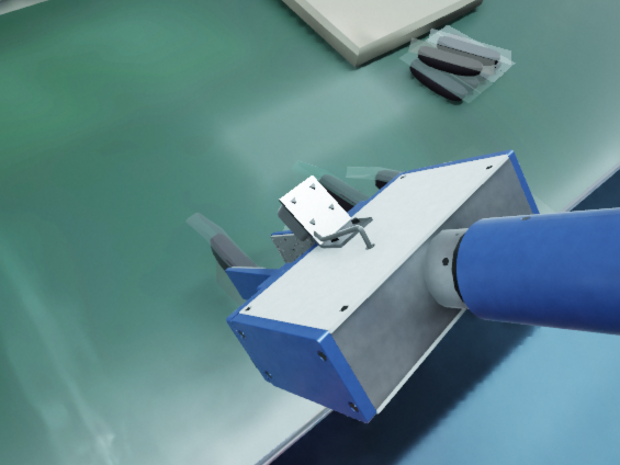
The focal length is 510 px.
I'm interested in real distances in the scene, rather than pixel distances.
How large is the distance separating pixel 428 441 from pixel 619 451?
466 millimetres

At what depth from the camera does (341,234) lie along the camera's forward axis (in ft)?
0.835

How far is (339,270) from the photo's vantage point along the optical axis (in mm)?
239

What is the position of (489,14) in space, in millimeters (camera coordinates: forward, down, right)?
(793, -341, 281)

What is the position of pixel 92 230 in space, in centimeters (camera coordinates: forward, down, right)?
(48.1, -0.2, -20.7)

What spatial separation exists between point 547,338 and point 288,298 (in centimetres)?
130.9

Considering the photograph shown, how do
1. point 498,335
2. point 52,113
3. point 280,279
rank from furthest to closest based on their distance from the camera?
point 498,335
point 52,113
point 280,279

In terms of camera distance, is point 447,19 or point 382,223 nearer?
point 382,223

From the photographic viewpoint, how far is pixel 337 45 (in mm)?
673

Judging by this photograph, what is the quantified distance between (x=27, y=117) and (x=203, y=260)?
0.874 feet

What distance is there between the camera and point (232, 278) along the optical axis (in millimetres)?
367

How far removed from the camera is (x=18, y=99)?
564 mm

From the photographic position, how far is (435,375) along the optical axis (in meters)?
1.253

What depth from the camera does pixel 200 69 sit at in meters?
0.632

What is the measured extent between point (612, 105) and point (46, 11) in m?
0.770

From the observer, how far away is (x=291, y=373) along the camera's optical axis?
23.3 centimetres

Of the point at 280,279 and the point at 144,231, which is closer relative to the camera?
the point at 280,279
